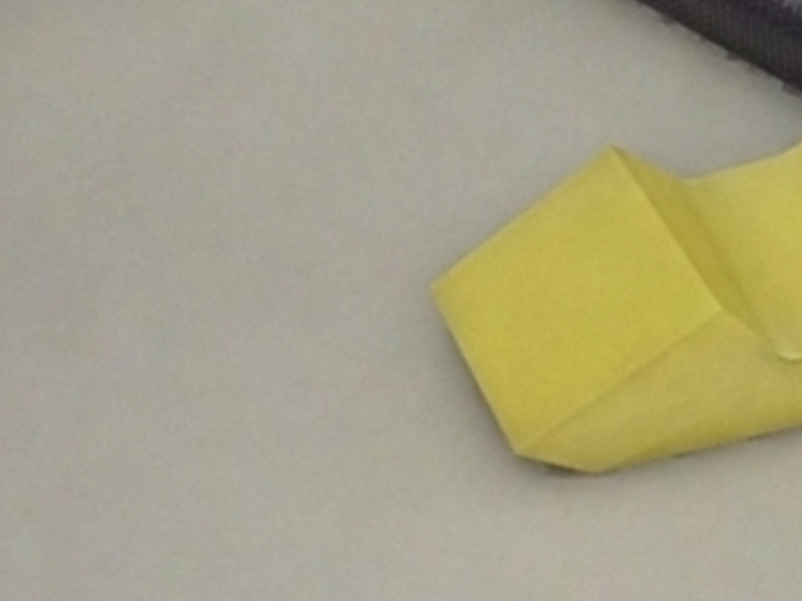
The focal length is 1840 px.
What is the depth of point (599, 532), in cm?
41.2
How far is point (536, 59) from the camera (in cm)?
52.0
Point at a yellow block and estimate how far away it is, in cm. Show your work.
Pixel: (776, 260)
Edges: (700, 176), (761, 433)
Apparent span = √((761 - 700)² + (433 - 176)²) = 264 px
Actual span ≈ 6.2 cm
Depth = focal length × actual span / apparent span = 1840 × 6.2 / 264 = 43.2 cm
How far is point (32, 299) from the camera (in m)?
0.47
